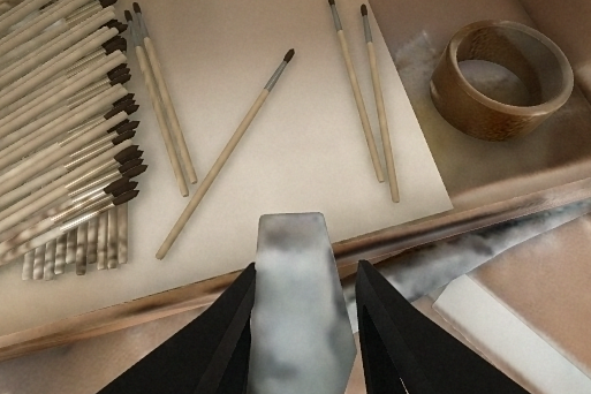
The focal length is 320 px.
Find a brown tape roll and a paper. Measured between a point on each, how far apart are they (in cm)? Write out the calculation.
Brown tape roll: at (537, 74), depth ≈ 26.4 cm
Paper: at (247, 22), depth ≈ 29.9 cm
Difference in the image plane ≈ 25.6 cm
Depth difference = 29.9 − 26.4 = 3.5 cm
Straight-line distance = √(difference in the image plane² + depth difference²) = √(25.6² + 3.5²) = 25.8 cm
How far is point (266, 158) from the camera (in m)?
0.243
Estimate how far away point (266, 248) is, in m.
0.104
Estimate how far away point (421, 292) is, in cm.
20.4
